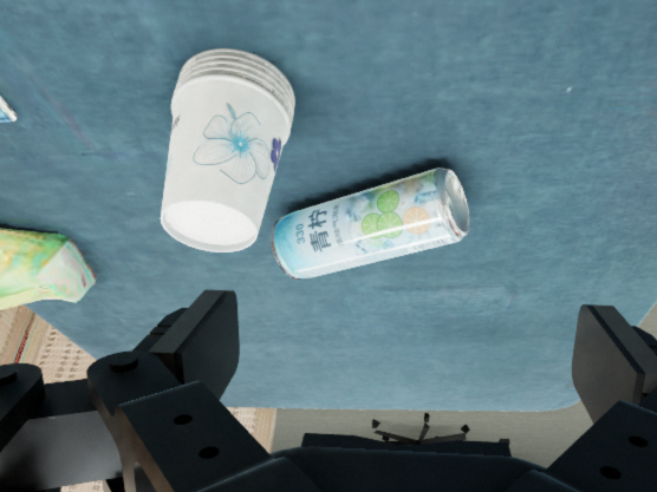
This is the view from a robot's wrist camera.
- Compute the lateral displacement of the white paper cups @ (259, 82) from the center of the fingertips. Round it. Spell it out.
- nine centimetres to the left
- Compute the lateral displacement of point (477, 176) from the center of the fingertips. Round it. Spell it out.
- five centimetres to the right
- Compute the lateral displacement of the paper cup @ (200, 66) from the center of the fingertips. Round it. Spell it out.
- twelve centimetres to the left
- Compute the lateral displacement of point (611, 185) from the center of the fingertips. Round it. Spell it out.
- sixteen centimetres to the right
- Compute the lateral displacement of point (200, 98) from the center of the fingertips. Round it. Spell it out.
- twelve centimetres to the left
